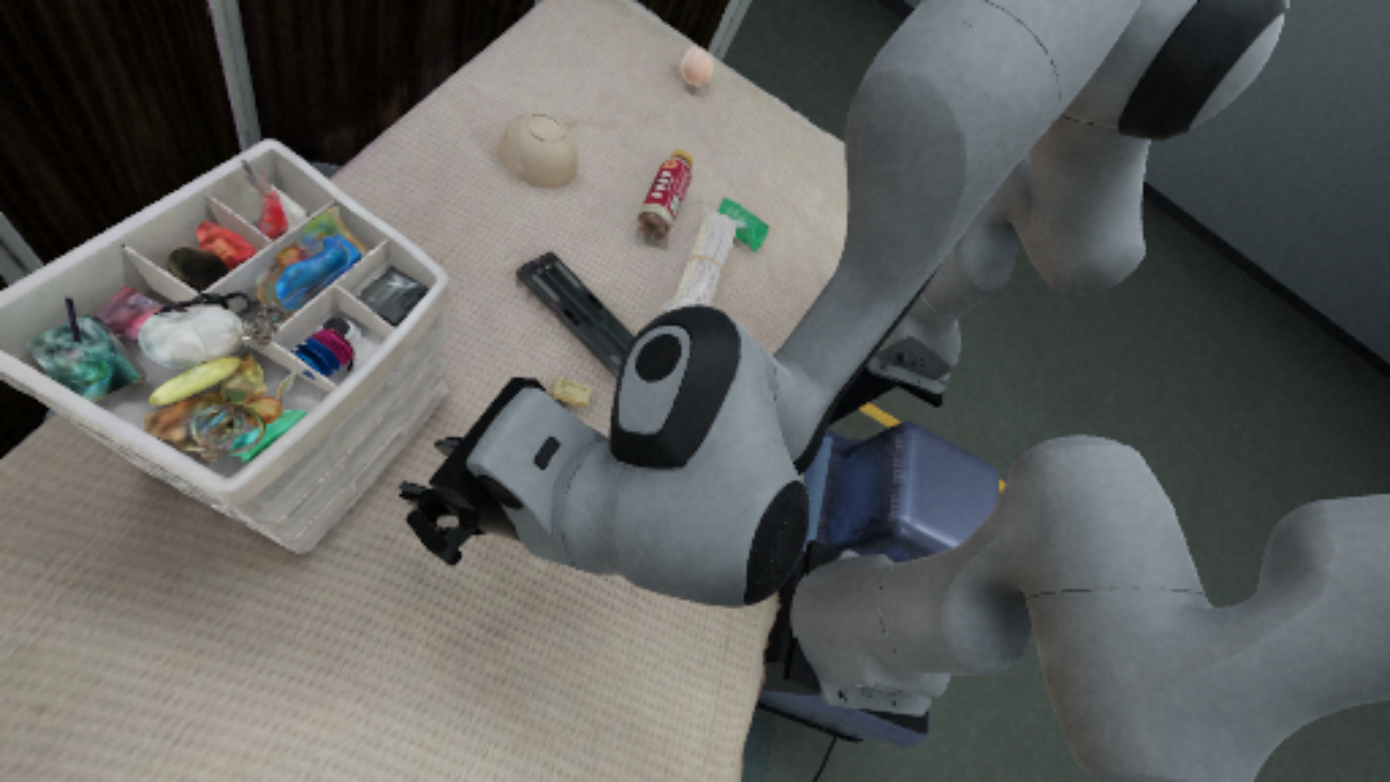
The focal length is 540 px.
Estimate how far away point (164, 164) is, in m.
1.00
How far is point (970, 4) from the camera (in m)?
0.29
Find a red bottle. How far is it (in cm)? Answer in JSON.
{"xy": [652, 218], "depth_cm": 79.4}
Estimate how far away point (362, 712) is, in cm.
47.1
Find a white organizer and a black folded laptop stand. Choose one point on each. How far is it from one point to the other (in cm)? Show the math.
White organizer: at (313, 460), depth ≈ 40.5 cm
Black folded laptop stand: at (595, 340), depth ≈ 69.5 cm
Offset across the image ≈ 19.6 cm
Depth offset = 69.5 − 40.5 = 29.0 cm
Straight-line distance = √(offset across the image² + depth offset²) = √(19.6² + 29.0²) = 35.0 cm
